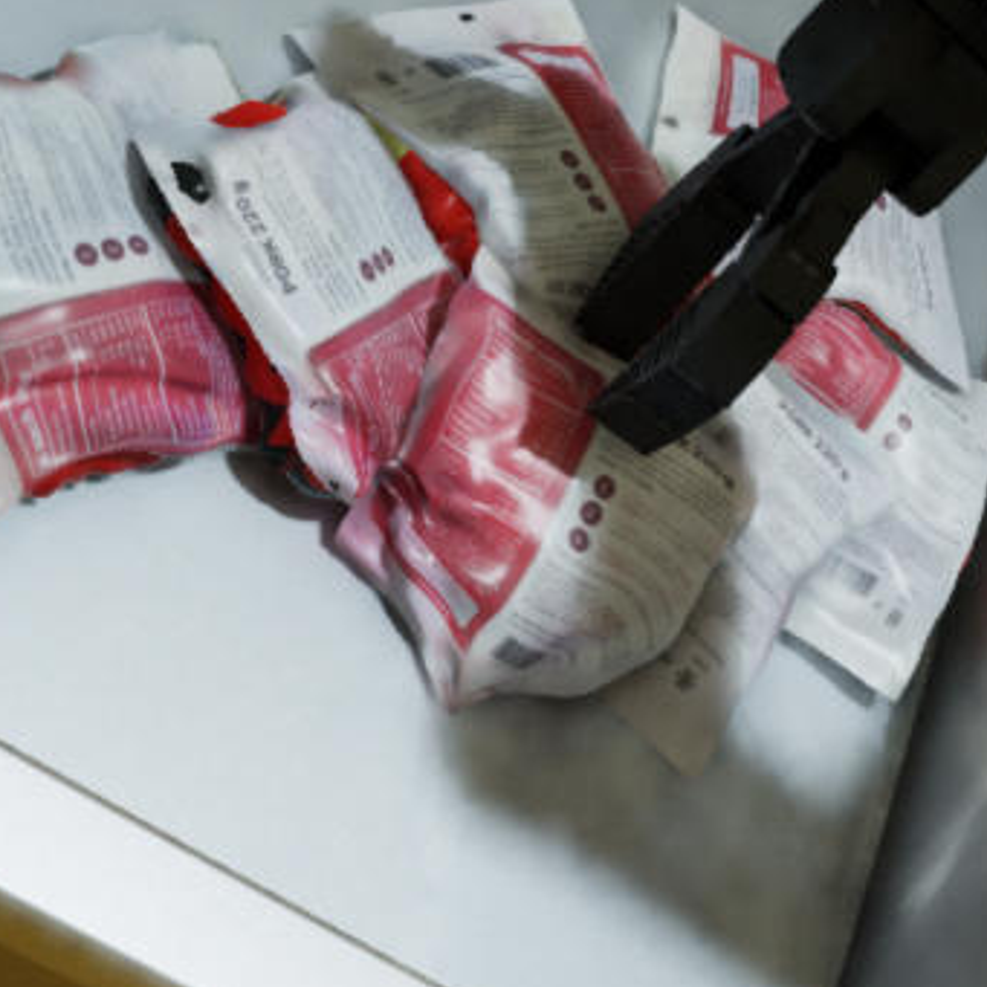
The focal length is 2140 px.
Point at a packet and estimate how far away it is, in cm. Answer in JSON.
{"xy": [467, 542], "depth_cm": 73.9}
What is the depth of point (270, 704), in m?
0.701
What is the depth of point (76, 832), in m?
0.398
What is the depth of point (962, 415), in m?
0.929
